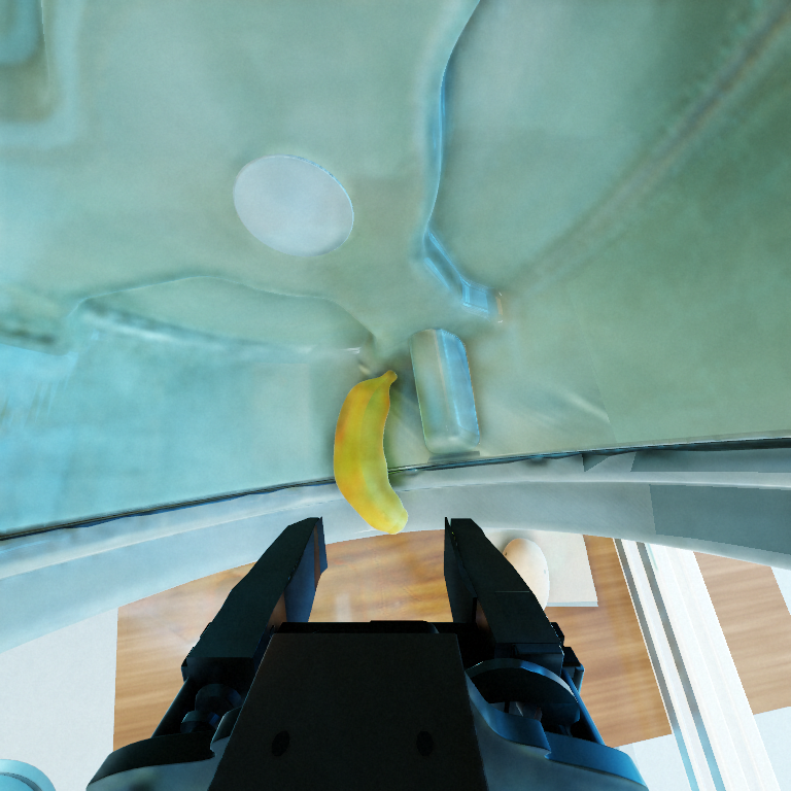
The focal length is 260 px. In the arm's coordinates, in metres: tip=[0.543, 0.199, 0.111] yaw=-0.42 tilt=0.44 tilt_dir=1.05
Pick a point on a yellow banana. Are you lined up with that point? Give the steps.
Yellow banana: at (370, 398)
Spot straight below the gripper: (382, 526)
Error right in the image ≈ -0.008 m
Error up in the image ≈ 0.067 m
Image right, in the arm's axes = (cos(yaw), sin(yaw)) = (cos(-0.42), sin(-0.42)) = (0.913, -0.408)
Image up, in the arm's axes = (-sin(yaw), cos(yaw)) = (0.408, 0.913)
Move = error right × image right + error up × image up = -0.008 × (0.913, -0.408) + 0.067 × (0.408, 0.913) = (0.020, 0.064) m
New position = tip + move = (0.543, 0.199) + (0.020, 0.064) = (0.563, 0.263) m
Distance to move = √(0.020² + 0.064²) = 0.067 m
Lined up (within 0.02 m)? 0.067 ≥ 0.02, so no
